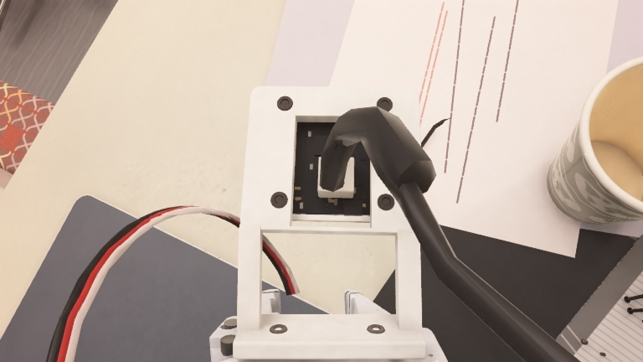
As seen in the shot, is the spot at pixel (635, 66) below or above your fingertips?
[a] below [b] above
b
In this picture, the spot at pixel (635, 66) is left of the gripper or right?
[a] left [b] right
b
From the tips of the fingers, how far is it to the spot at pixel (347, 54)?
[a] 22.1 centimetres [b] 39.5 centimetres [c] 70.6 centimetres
a
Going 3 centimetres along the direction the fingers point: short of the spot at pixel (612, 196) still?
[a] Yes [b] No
b
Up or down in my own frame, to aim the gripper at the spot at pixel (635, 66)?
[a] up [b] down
a
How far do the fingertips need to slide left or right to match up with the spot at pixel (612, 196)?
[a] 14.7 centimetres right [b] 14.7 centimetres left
a
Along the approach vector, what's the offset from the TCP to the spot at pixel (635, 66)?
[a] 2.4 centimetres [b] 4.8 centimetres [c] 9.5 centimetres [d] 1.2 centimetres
a
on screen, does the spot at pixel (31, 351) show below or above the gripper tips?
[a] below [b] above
a
